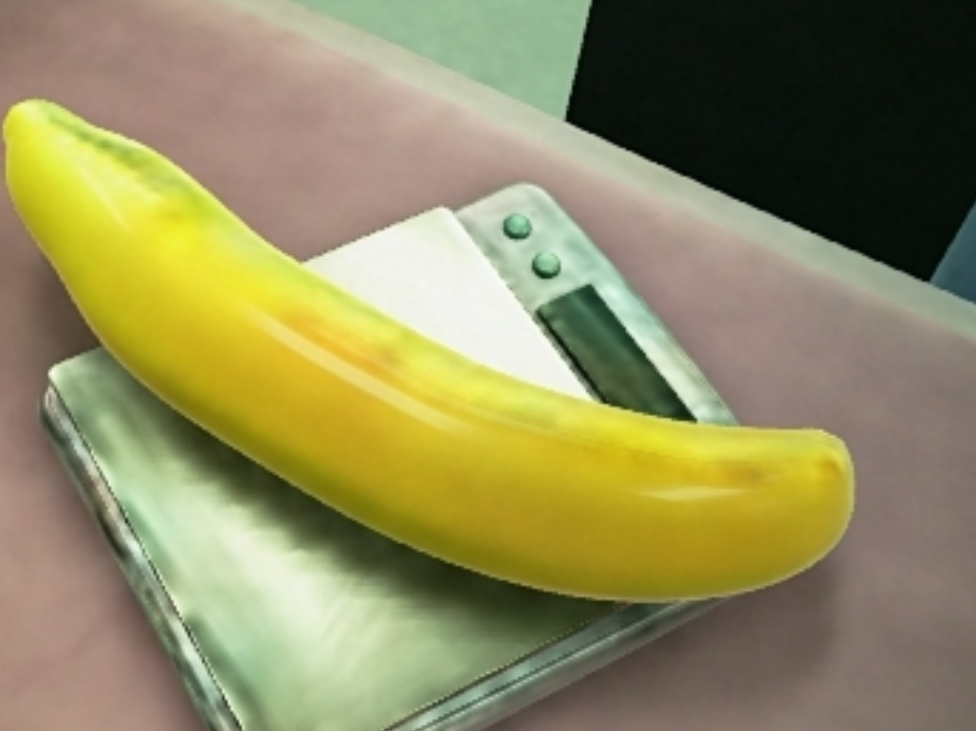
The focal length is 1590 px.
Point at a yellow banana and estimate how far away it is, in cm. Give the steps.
Location: (243, 374)
Opposite edges: (34, 241), (803, 568)
Span in pixels = √((803 - 34)² + (568 - 241)²) = 836 px
Physical span ≈ 15.7 cm
Depth = focal length · physical span / span in pixels = 1590 · 15.7 / 836 = 29.9 cm
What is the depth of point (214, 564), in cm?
30.0
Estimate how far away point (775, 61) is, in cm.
50.9
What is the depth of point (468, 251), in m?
0.341
